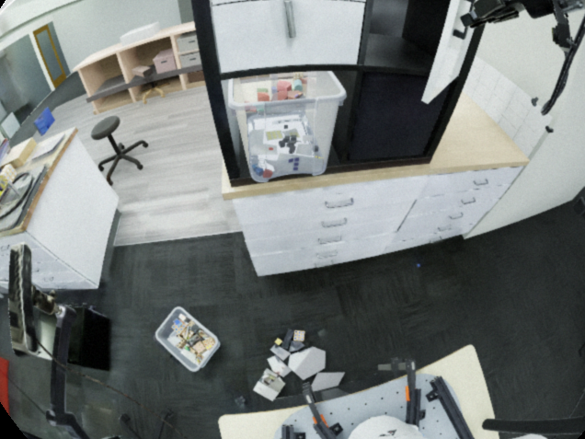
camera range to the drawer at pixel (392, 226) = 1.22 metres
camera range to the low clear tub at pixel (164, 331) = 1.25 metres
camera range to the surface at (514, 126) = 0.98 metres
